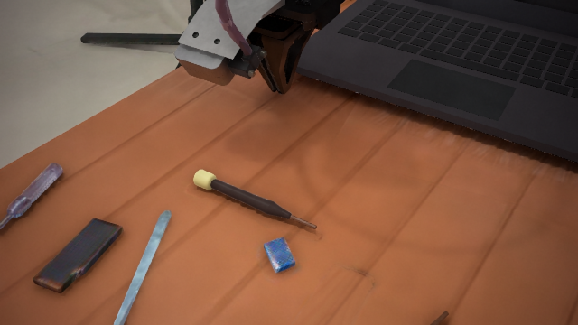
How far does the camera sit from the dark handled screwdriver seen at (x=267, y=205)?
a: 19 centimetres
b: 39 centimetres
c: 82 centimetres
b: 39 centimetres
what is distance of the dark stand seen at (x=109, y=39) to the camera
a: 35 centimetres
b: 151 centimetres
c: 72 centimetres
b: 151 centimetres
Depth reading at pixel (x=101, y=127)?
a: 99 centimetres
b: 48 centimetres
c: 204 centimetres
b: 48 centimetres
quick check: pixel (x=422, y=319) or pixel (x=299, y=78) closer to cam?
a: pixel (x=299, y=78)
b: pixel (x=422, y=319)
b: pixel (x=422, y=319)
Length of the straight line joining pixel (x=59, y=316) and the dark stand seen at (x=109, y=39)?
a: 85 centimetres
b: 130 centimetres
b: 130 centimetres
